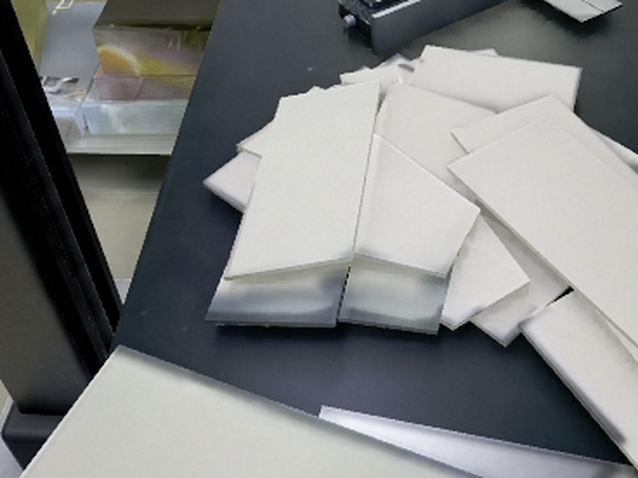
Which has more distance from the camera: the offcut at (559, 215) or the spot at pixel (172, 77)?
the spot at pixel (172, 77)
Which has more distance from the camera: the spot at pixel (468, 148) or the combination square at (370, 9)?
the combination square at (370, 9)
Which has more distance from the camera: the spot at pixel (82, 30) or the spot at pixel (52, 413)?
the spot at pixel (82, 30)
Which has more distance from the camera: the spot at pixel (80, 387) or the spot at pixel (170, 101)?
the spot at pixel (170, 101)
is the spot at pixel (16, 404) further away than 2000 millimetres from cam
nope
